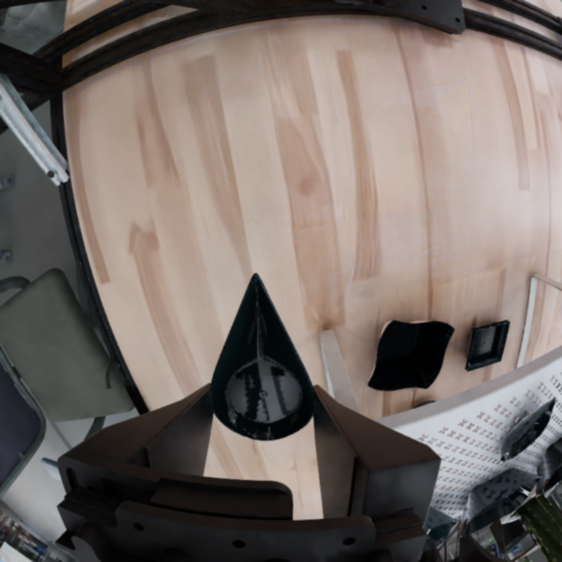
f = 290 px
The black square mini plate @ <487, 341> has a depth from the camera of 303 millimetres.
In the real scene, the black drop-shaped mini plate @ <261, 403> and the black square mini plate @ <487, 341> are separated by 326 millimetres, point to point.
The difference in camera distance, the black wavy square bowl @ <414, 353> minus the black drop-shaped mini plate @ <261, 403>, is 173 millimetres.
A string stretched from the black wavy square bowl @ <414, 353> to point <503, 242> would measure 176 millimetres.
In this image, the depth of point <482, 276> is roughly 284 millimetres.
